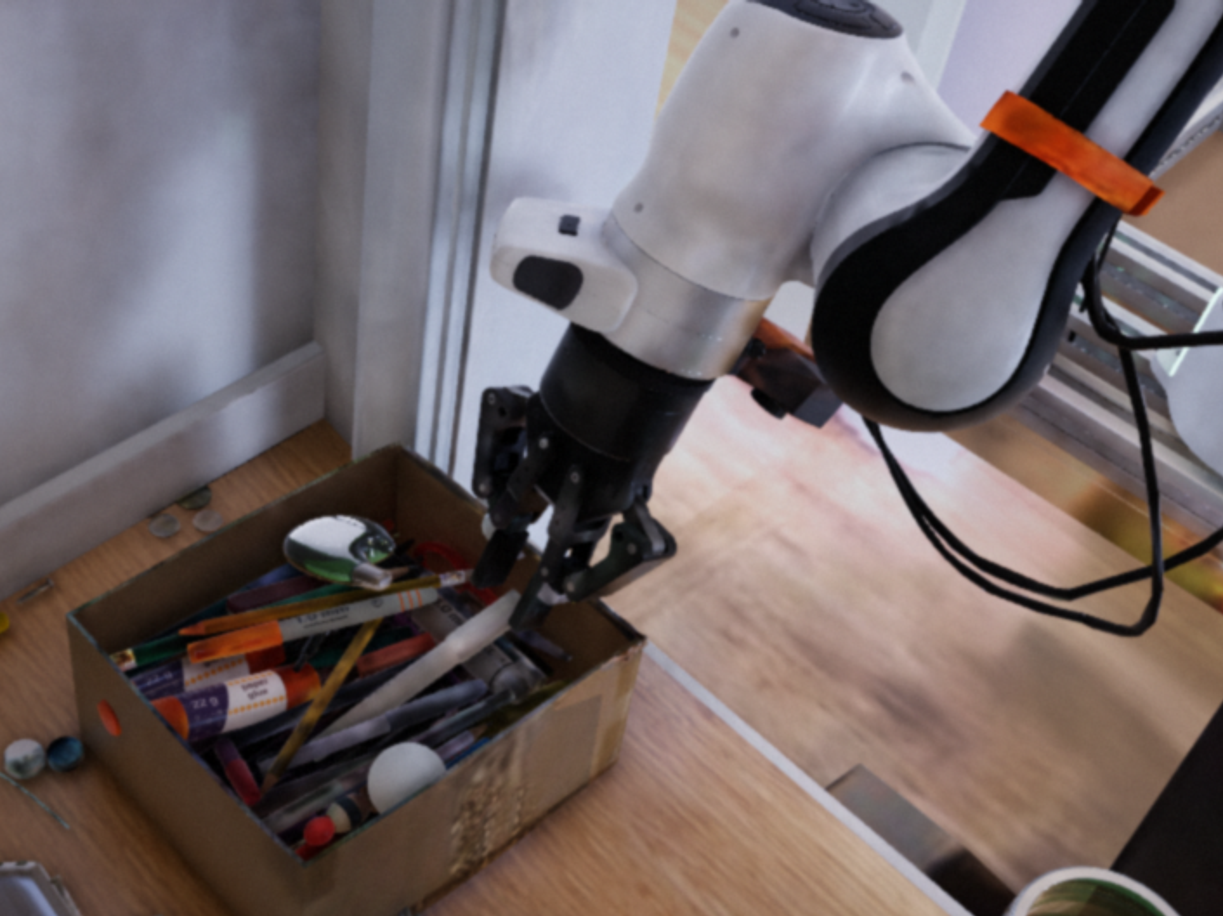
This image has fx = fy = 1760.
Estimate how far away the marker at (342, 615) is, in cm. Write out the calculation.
Real span ≈ 8.7 cm
Edges: (281, 631), (437, 592)
Span in the image = √((437 - 281)² + (631 - 592)²) = 161 px
Depth = focal length · real span / span in the image = 1760 · 8.7 / 161 = 95.1 cm
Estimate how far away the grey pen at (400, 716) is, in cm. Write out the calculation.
Real span ≈ 10.7 cm
Edges: (293, 757), (485, 685)
Span in the image = √((485 - 293)² + (757 - 685)²) = 205 px
Depth = focal length · real span / span in the image = 1760 · 10.7 / 205 = 91.9 cm
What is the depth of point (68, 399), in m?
0.988
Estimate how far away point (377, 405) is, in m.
1.077
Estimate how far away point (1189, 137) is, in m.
1.485
